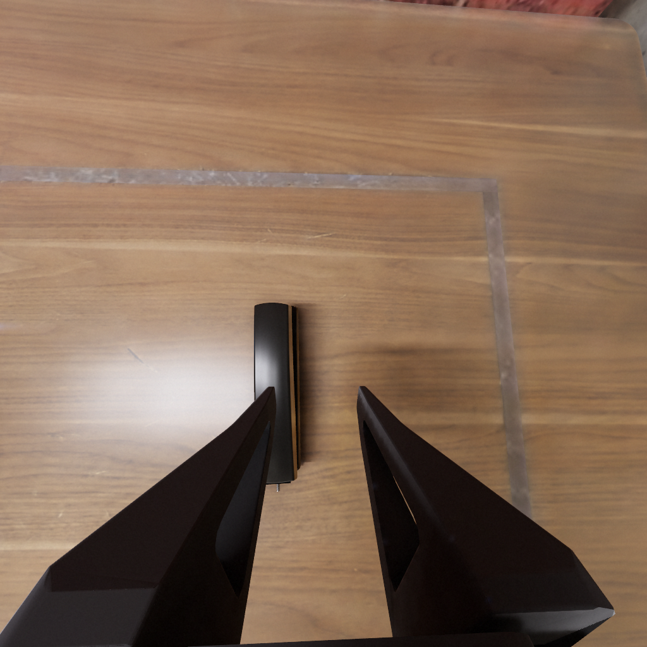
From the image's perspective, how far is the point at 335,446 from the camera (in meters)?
0.226

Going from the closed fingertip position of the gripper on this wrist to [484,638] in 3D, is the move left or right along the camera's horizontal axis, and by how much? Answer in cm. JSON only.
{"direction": "right", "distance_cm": 2.4}

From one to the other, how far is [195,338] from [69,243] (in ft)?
0.547

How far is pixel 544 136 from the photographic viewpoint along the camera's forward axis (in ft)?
0.930

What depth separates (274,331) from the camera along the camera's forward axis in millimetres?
187

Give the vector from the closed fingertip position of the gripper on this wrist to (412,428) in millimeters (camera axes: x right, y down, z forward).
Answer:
(92, 71, 122)

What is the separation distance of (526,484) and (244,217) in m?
0.400

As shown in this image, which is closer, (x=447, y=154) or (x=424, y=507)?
(x=424, y=507)

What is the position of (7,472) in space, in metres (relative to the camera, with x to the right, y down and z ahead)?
(-0.288, 0.136, 0.211)

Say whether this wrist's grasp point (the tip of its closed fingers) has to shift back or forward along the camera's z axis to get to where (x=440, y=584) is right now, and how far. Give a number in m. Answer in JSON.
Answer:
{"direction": "back", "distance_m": 0.067}

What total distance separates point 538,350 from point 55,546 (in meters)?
0.500

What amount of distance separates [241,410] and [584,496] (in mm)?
352

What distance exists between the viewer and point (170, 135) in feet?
0.856

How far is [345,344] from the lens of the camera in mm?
240

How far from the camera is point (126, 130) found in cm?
25.9

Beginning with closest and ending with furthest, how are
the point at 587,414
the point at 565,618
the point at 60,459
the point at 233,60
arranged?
the point at 565,618, the point at 60,459, the point at 587,414, the point at 233,60

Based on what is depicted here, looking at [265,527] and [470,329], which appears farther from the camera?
[470,329]

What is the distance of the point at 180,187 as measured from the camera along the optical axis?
25.3cm

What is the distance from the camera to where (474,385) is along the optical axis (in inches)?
9.46

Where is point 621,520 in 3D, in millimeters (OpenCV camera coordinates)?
(296, 196, 230)

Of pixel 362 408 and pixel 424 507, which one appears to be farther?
pixel 362 408

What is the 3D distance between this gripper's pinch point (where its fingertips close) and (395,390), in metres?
0.151

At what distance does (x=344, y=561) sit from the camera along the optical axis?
0.702 ft

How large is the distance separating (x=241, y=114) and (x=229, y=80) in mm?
48

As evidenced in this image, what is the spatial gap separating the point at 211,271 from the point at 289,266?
0.081 m

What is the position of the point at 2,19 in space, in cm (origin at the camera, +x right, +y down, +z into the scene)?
(-37.5, -35.5, 27.0)

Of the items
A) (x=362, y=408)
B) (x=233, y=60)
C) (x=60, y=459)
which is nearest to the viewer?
(x=362, y=408)
